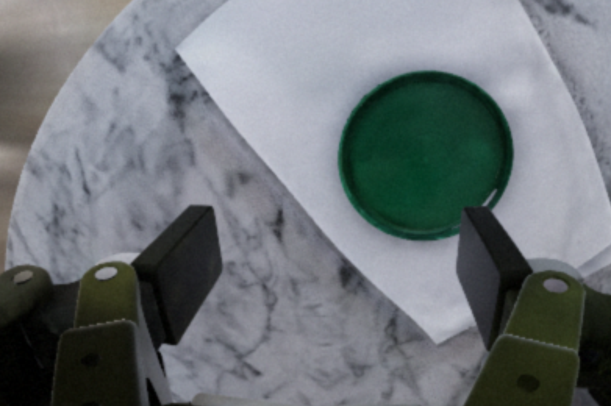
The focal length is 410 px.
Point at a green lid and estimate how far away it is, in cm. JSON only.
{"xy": [436, 133], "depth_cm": 19.7}
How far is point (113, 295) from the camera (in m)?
0.059
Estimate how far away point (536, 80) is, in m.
0.194
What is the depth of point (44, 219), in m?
0.218
